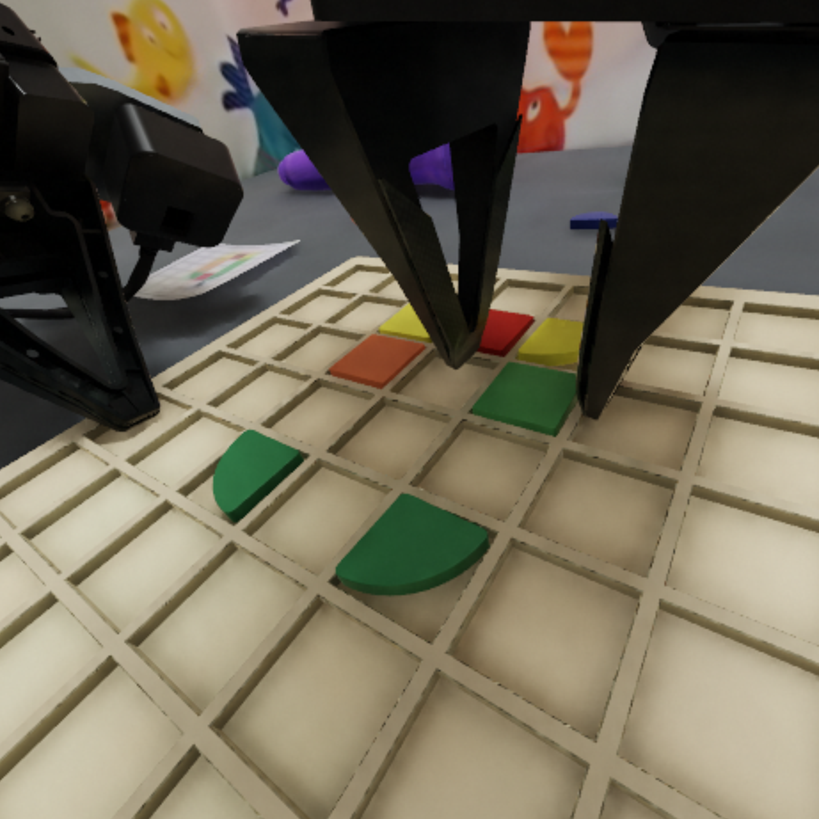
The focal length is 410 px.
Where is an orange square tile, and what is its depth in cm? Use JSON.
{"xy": [388, 363], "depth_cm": 14.1}
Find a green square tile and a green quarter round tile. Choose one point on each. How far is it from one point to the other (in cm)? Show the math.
Green square tile: at (517, 393), depth: about 11.9 cm
Green quarter round tile: at (240, 484), depth: about 10.9 cm
Offset in the image plane: about 7.9 cm
Depth offset = 11.9 - 10.9 = 1.0 cm
Total distance = sqrt(offset in the image plane^2 + depth offset^2) = sqrt(7.9^2 + 1.0^2) = 8.0 cm
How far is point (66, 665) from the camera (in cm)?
8.5
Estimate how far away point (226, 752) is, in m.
0.067
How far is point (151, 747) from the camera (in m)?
0.072
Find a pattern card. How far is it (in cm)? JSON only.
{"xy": [198, 276], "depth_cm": 25.8}
